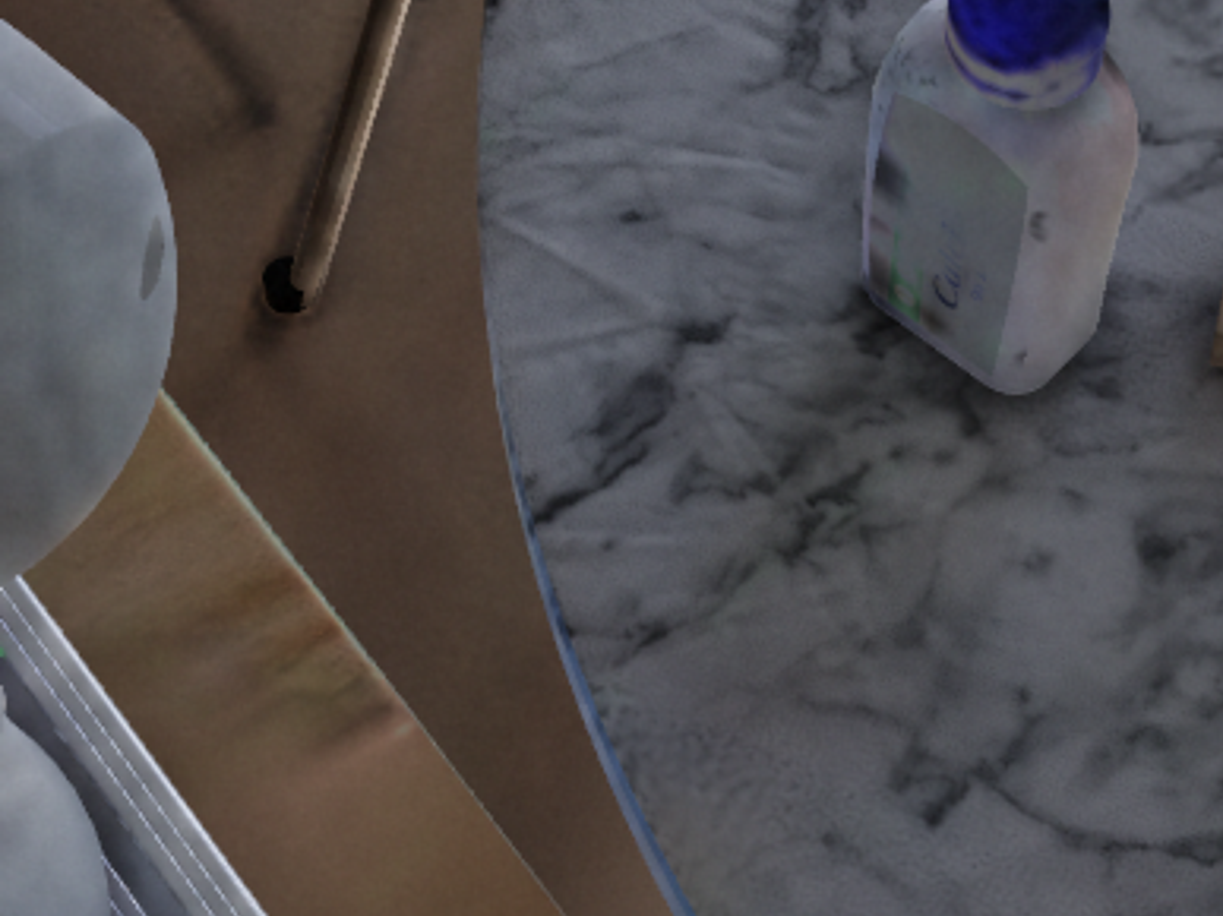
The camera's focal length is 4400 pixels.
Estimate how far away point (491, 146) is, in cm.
115.2
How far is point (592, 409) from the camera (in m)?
1.11
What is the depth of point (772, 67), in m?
1.17
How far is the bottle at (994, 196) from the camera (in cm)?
108.3
